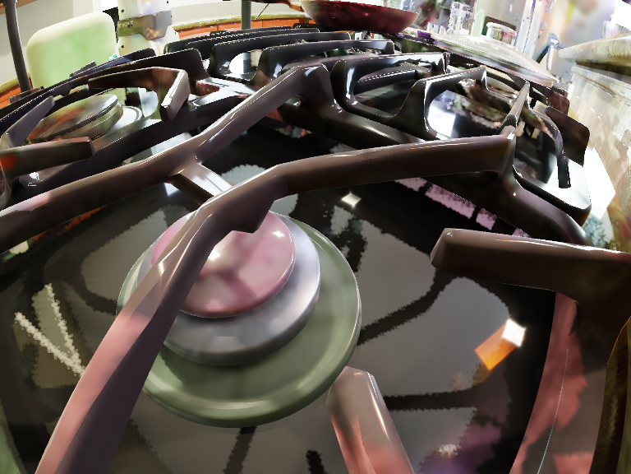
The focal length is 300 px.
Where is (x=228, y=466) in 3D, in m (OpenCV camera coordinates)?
(-0.023, 0.060, 0.060)

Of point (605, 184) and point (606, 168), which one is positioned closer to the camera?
point (605, 184)

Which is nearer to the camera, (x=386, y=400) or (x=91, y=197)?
(x=91, y=197)

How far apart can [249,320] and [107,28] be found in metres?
0.77

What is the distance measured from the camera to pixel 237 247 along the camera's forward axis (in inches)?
3.12

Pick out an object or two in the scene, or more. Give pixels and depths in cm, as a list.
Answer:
- stove grate (46, 203): 5.0 cm
- frying pan (361, 21): 35.0 cm
- glass lid (499, 56): 25.0 cm
- burner cap (66, 115): 16.2 cm

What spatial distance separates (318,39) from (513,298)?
323mm

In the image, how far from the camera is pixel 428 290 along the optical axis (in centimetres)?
10.7

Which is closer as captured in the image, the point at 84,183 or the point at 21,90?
the point at 84,183

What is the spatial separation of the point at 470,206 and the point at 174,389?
15.7cm

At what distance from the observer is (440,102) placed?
29.1cm

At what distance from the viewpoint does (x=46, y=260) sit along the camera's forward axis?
0.335 feet

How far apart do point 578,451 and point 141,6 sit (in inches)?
28.11

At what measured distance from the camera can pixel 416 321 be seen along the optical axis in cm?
9.7

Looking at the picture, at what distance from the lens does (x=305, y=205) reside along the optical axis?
0.457ft

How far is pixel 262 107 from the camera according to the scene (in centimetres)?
9.7

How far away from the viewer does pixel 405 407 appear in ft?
0.24

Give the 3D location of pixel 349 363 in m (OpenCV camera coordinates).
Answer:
(0.010, 0.038, 0.085)
